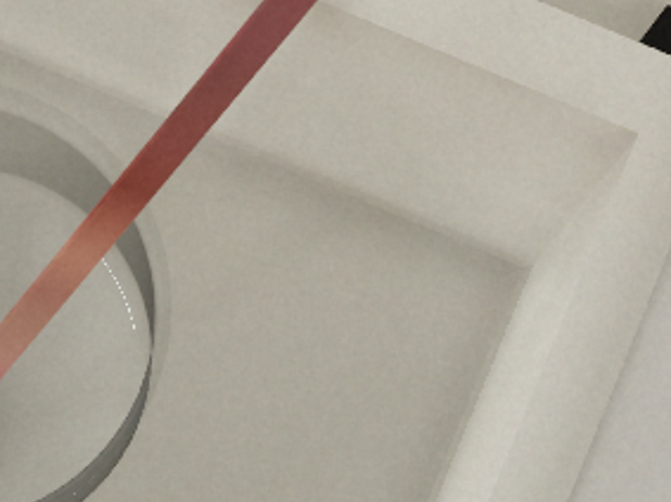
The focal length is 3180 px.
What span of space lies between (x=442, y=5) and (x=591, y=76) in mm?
22

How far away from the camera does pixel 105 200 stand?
45.6cm

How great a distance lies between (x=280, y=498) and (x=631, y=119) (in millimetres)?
125

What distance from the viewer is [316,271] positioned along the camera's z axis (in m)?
0.53

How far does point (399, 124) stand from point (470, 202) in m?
0.04

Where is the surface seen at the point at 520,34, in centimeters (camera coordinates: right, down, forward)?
(2.5, -2.9, 42.9)

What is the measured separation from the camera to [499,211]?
19.94 inches

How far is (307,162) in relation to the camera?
20.76 inches

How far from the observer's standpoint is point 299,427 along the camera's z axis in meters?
0.53

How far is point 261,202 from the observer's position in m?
0.53

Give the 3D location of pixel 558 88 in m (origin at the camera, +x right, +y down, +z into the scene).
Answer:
(0.030, -0.022, 0.428)

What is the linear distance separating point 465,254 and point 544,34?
109mm

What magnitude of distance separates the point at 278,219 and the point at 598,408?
0.12 meters

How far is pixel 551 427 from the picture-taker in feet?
1.38

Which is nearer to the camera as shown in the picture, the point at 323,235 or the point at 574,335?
the point at 574,335

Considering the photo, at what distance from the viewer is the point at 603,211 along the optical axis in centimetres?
43.1

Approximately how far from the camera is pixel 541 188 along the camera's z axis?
480 mm

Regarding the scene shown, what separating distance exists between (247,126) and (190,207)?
21mm

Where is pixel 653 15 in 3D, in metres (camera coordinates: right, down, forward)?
(0.049, -0.036, 0.489)
